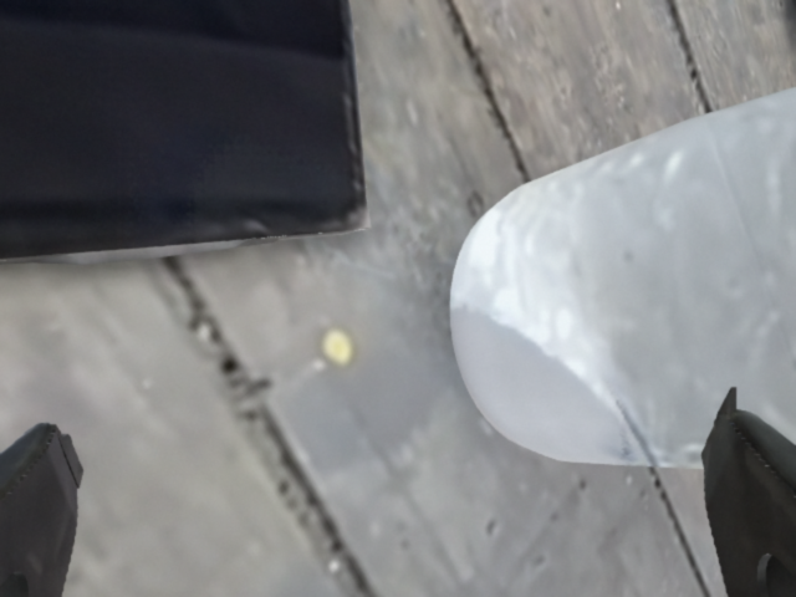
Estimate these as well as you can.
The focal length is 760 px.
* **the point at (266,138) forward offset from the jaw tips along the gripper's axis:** 11 cm
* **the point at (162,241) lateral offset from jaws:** 6 cm left
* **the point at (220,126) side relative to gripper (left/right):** left
